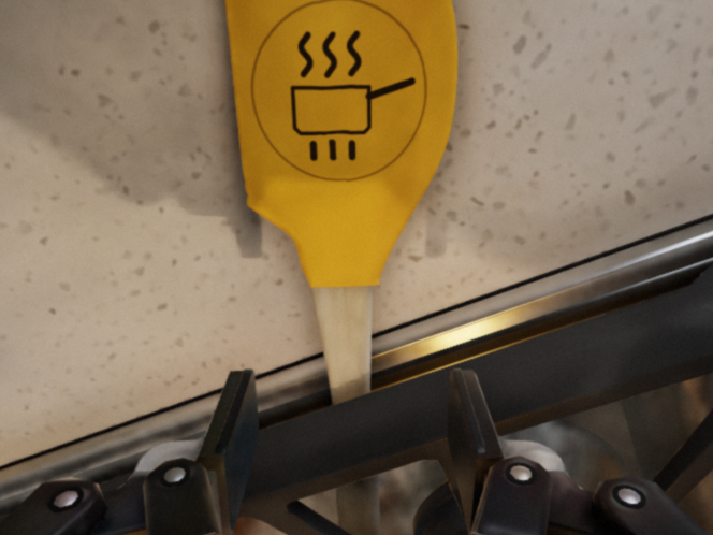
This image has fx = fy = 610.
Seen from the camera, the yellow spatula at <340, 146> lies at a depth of 0.176 metres.
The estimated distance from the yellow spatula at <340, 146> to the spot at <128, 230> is 0.081 metres.
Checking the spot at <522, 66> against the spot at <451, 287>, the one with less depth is the spot at <522, 66>.
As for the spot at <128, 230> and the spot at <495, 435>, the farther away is the spot at <128, 230>.
